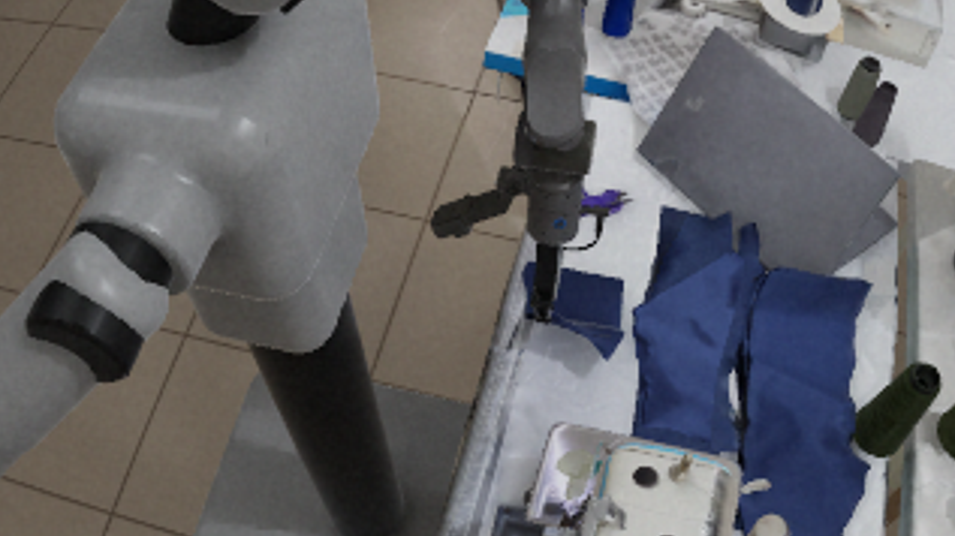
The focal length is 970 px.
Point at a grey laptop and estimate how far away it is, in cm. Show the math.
Position in the image: (742, 134)
Edges: (675, 89), (867, 249)
Apparent span = √((867 − 675)² + (249 − 89)²) = 250 px
True span ≈ 34.9 cm
Distance from the camera = focal length × true span / apparent span = 970 × 34.9 / 250 = 135.4 cm
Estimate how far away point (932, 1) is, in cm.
147.6
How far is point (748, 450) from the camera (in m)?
1.144
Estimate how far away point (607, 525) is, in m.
0.876
